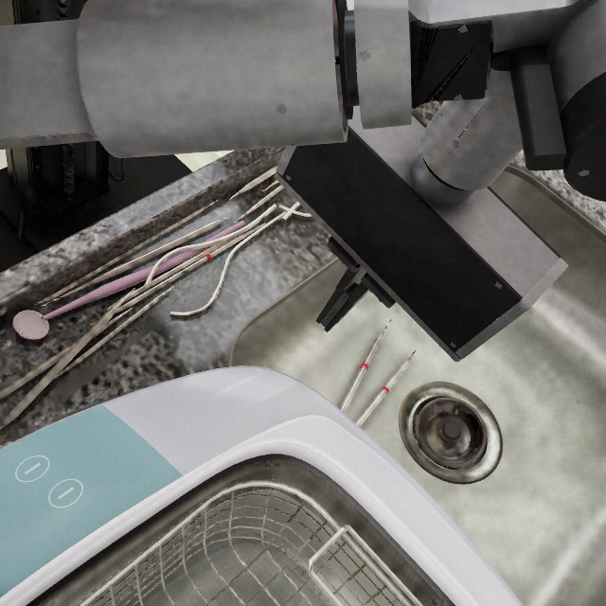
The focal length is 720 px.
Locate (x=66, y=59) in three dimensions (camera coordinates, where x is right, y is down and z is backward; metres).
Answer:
(-0.089, -0.092, -0.271)

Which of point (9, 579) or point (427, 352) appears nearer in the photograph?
point (9, 579)

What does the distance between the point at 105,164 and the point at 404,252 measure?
0.872 meters

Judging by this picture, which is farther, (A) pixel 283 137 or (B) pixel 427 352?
(B) pixel 427 352

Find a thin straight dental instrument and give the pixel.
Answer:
(153, 252)

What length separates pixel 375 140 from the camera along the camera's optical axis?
1.247ft

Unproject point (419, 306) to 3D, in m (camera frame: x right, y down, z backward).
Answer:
(0.068, 0.002, -0.420)

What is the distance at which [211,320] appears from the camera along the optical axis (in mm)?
496

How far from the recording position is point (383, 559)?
0.288 meters

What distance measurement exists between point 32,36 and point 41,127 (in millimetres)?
34

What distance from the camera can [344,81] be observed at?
0.249 m

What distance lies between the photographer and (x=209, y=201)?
55.4 centimetres

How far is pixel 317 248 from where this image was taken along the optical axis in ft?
1.828

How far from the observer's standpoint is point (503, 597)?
0.871 ft

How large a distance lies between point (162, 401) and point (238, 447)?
0.121 ft

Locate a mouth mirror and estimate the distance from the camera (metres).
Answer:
[23,323], 0.453 metres

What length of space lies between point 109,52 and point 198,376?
0.424ft

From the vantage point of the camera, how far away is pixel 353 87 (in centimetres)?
25.5

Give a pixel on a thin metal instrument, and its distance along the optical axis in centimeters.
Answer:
(243, 229), 53.7 centimeters

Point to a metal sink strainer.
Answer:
(448, 431)

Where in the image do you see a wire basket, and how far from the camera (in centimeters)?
(341,533), 27.5 centimeters

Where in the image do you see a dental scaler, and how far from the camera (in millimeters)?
(350, 395), 620 millimeters

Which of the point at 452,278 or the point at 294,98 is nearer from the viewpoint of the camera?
the point at 294,98
